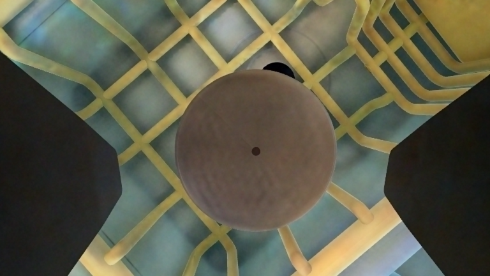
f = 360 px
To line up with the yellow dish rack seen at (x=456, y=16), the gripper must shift right.
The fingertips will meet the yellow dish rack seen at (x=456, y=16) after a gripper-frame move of 7.7 cm to the right, 3.1 cm up and 6.5 cm forward.
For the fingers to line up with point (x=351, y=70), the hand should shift 4.8 cm to the right.
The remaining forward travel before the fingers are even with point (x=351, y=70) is 9.0 cm.
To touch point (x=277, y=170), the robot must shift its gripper 0.7 cm to the right, 0.8 cm down and 1.4 cm forward.
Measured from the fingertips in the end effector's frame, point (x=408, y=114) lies 7.3 cm to the right, 1.3 cm down and 8.1 cm forward.
